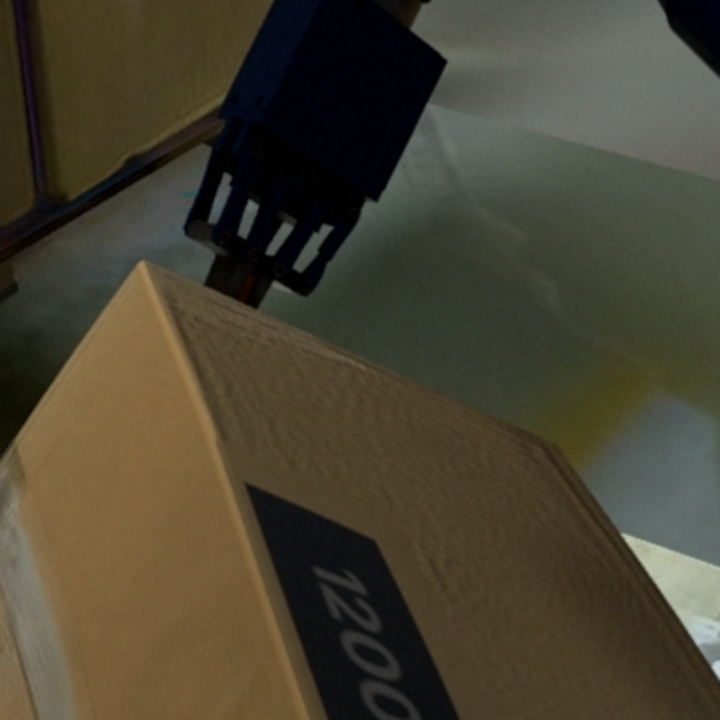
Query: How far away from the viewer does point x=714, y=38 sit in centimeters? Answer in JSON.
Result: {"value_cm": 77}
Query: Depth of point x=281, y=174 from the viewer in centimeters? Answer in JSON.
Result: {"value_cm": 83}
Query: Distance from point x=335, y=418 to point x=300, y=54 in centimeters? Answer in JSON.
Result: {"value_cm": 18}
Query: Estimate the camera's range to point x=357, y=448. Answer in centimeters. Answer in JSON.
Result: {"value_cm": 76}
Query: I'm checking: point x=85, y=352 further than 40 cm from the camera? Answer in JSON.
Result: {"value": true}
